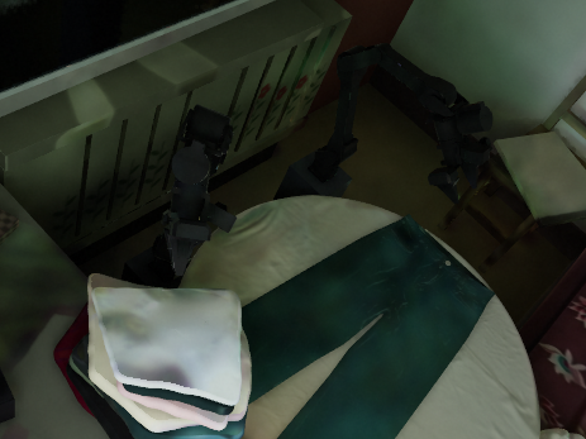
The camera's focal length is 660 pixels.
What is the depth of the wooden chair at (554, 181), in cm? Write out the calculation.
Real span ≈ 44.2 cm
Edge pixels: (520, 136), (583, 219)
Apparent span = √((583 − 520)² + (219 − 136)²) = 104 px
Distance from the camera = focal length × real span ÷ apparent span = 660 × 44.2 ÷ 104 = 280.5 cm
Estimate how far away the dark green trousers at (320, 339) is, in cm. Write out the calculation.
Real span ≈ 46.1 cm
Edge pixels: (261, 296), (415, 409)
Apparent span = √((415 − 261)² + (409 − 296)²) = 191 px
Distance from the camera = focal length × real span ÷ apparent span = 660 × 46.1 ÷ 191 = 159.3 cm
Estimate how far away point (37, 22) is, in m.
1.376
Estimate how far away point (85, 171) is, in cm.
180.4
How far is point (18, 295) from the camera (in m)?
1.397
